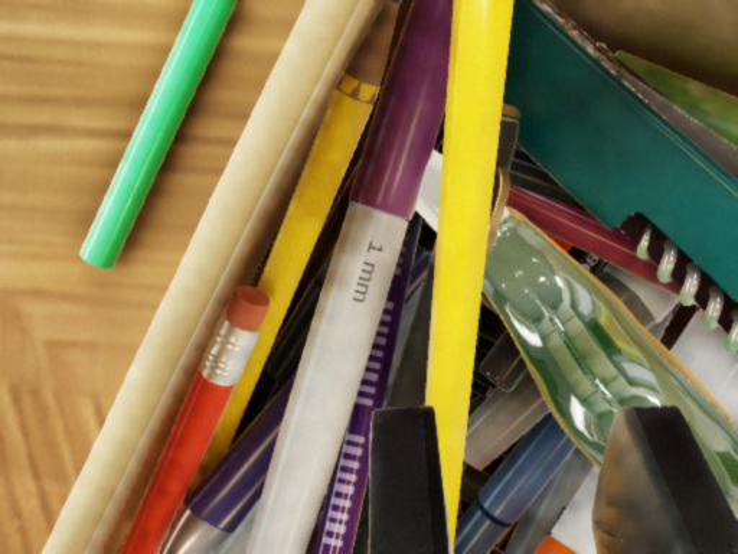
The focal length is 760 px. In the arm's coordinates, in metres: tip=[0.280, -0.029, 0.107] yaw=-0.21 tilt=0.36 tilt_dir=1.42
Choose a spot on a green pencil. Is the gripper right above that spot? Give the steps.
Green pencil: pixel (182, 71)
Where the gripper would land: (460, 312)
Gap right in the image ≈ -0.064 m
Gap up in the image ≈ 0.049 m
Image right, in the arm's axes = (cos(yaw), sin(yaw)) = (cos(-0.21), sin(-0.21)) = (0.978, -0.208)
Image up, in the arm's axes = (-sin(yaw), cos(yaw)) = (0.208, 0.978)
Move = gap right × image right + gap up × image up = -0.064 × (0.978, -0.208) + 0.049 × (0.208, 0.978) = (-0.052, 0.061) m
New position = tip + move = (0.280, -0.029) + (-0.052, 0.061) = (0.228, 0.032) m
Length of the move = √((-0.052)² + 0.061²) = 0.080 m
Lined up (within 0.02 m)? 0.080 ≥ 0.02, so no
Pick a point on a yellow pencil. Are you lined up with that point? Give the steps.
Yellow pencil: pixel (474, 71)
Where the gripper would land: (460, 312)
Gap right in the image ≈ -0.006 m
Gap up in the image ≈ 0.047 m
Image right, in the arm's axes = (cos(yaw), sin(yaw)) = (cos(-0.21), sin(-0.21)) = (0.978, -0.208)
Image up, in the arm's axes = (-sin(yaw), cos(yaw)) = (0.208, 0.978)
Move = gap right × image right + gap up × image up = -0.006 × (0.978, -0.208) + 0.047 × (0.208, 0.978) = (0.004, 0.047) m
New position = tip + move = (0.280, -0.029) + (0.004, 0.047) = (0.284, 0.018) m
Length of the move = √(0.004² + 0.047²) = 0.047 m
Lined up (within 0.02 m)? 0.047 ≥ 0.02, so no
